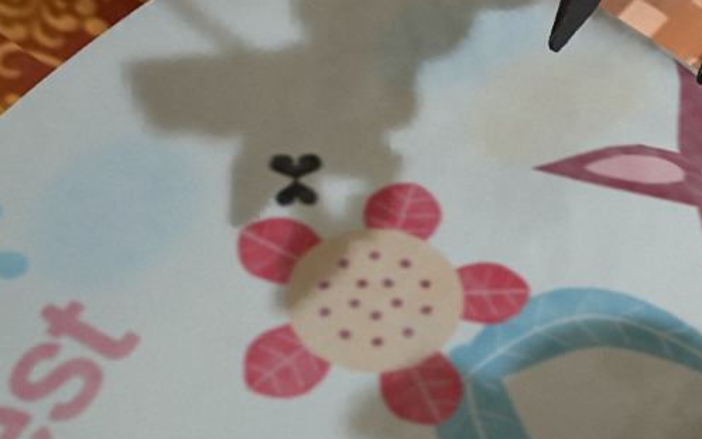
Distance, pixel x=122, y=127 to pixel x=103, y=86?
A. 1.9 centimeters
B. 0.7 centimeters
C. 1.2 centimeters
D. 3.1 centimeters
D
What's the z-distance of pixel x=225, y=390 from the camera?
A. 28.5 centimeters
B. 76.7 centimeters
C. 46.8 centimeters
B
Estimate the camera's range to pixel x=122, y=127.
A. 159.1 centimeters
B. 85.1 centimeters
B
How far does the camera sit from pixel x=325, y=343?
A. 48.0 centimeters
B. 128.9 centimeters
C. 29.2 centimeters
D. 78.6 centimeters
D
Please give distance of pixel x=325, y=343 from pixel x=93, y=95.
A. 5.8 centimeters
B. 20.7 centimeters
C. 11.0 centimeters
B
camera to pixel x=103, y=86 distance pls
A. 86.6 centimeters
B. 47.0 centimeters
A
